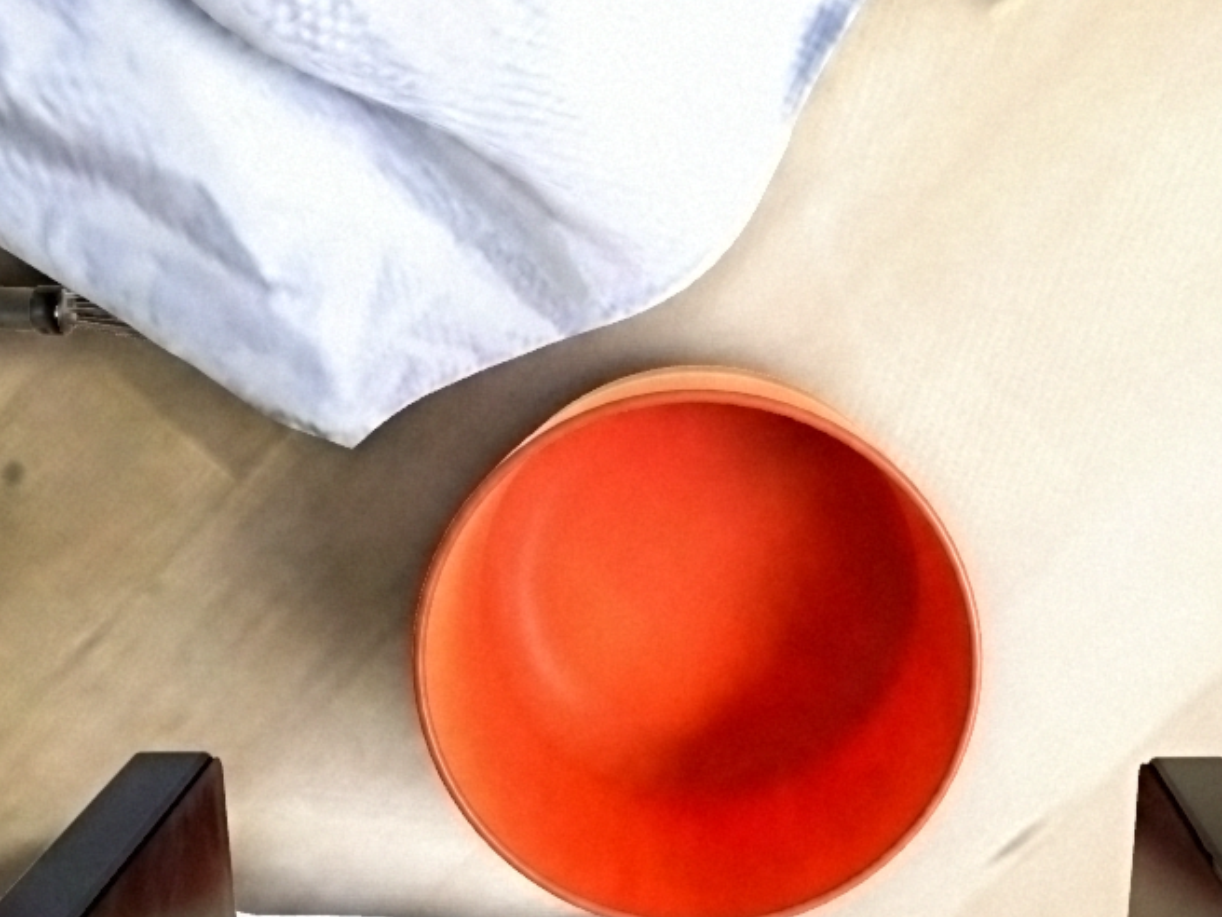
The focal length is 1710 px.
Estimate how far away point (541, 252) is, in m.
0.20
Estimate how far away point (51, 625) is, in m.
0.27
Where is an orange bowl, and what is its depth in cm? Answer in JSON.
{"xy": [749, 690], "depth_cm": 26.8}
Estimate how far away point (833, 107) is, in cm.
25.2
